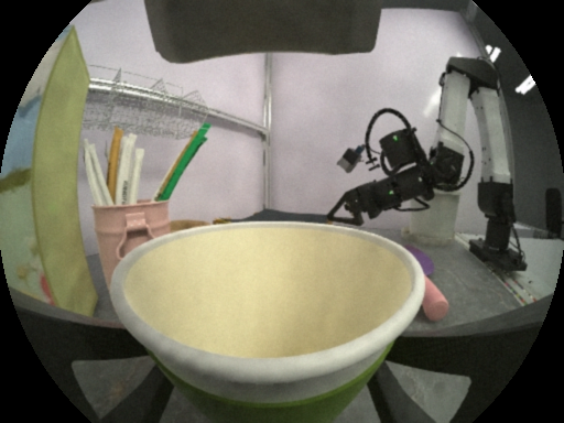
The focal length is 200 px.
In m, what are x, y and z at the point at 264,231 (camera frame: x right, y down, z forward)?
(-0.009, 0.011, 0.101)

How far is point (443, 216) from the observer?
362mm

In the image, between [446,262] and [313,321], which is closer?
[313,321]

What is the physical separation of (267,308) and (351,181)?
66.9cm

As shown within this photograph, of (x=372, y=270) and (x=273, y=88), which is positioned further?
(x=273, y=88)

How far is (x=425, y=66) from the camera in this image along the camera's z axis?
0.464 meters

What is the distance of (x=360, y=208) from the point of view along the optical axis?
34.0cm

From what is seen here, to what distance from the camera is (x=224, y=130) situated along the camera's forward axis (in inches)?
25.37

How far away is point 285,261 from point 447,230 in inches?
19.29

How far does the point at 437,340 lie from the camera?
0.091ft

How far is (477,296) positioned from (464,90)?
368 mm

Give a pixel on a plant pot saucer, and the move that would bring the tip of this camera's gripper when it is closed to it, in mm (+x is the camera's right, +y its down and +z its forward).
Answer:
(411, 237), offset (335, 7, 352)

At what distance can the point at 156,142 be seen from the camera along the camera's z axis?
43.7 cm

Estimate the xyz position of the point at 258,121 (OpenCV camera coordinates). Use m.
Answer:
(-0.104, -0.396, 0.798)

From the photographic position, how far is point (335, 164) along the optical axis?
0.714 m

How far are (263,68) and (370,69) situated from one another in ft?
1.655

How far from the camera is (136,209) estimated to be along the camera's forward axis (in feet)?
0.457

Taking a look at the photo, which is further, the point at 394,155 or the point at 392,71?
the point at 392,71
